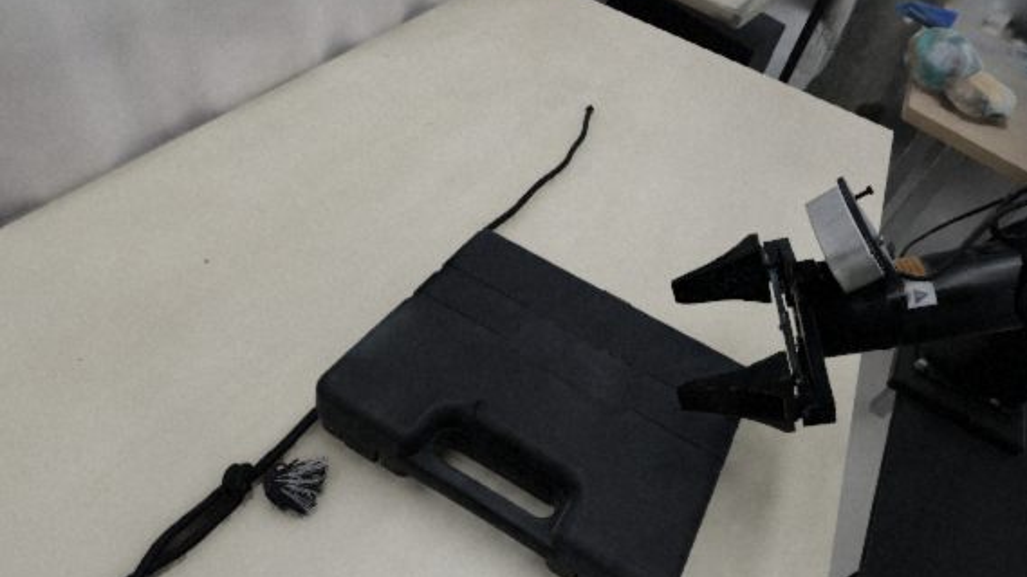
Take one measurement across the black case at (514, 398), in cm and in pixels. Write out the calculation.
Real span ≈ 26.3 cm
Edge pixels: (377, 324), (708, 504)
Span in pixels = √((708 - 377)² + (504 - 324)²) = 377 px
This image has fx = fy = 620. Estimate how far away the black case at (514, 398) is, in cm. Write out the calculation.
Depth = focal length · real span / span in pixels = 620 · 26.3 / 377 = 43.3 cm
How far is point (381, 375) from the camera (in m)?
0.419
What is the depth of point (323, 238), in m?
0.567
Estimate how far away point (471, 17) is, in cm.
92.2
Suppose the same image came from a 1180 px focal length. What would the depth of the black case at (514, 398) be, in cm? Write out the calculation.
Depth = focal length · real span / span in pixels = 1180 · 26.3 / 377 = 82.3 cm
